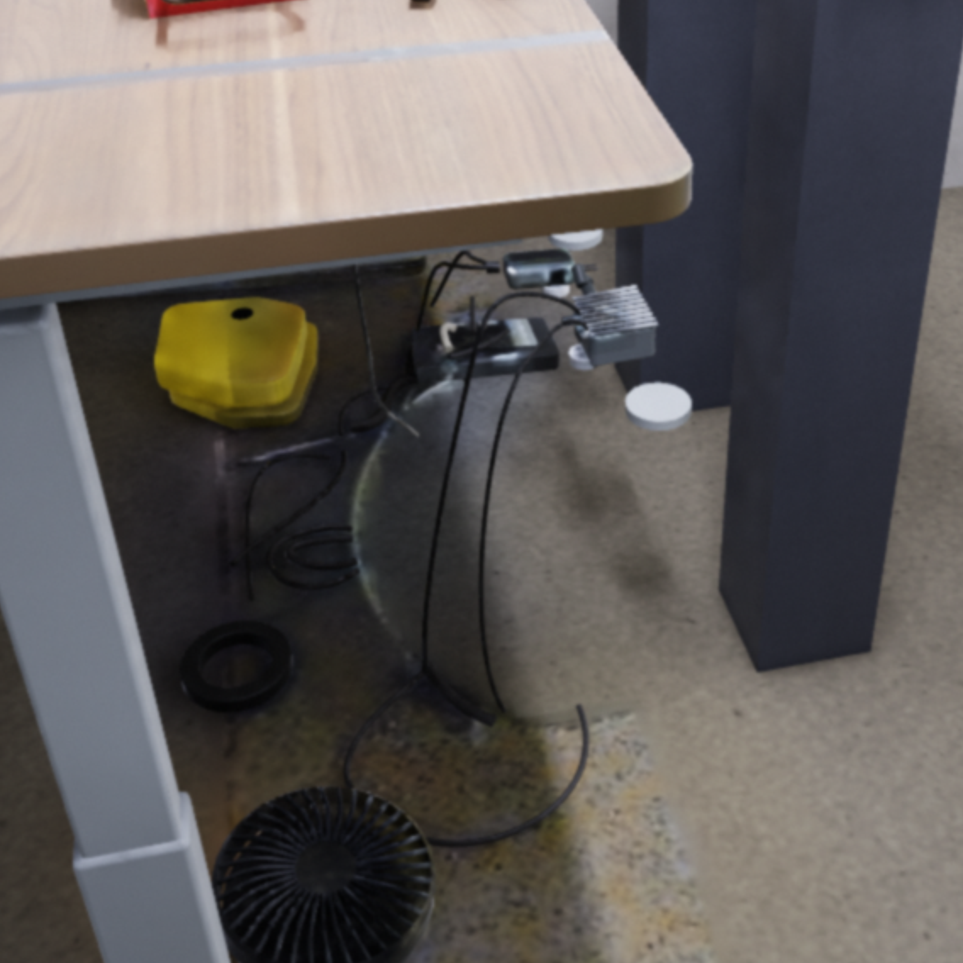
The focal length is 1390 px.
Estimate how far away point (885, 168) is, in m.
1.265
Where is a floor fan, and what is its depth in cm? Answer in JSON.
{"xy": [360, 921], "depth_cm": 125.0}
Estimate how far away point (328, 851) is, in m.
1.307
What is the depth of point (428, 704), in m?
1.570
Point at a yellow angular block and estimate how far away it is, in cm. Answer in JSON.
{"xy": [231, 346], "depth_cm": 205.4}
